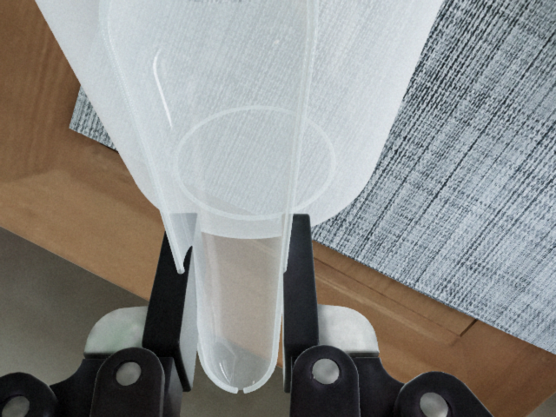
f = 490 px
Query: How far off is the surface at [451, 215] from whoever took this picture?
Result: 11.0 inches
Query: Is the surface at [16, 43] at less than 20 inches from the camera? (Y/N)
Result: Y
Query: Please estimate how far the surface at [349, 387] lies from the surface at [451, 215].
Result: 8.4 inches
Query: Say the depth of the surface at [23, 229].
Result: 12.6 inches
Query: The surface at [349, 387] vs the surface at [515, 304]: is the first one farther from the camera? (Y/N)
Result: N
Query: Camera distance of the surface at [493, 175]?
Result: 10.5 inches
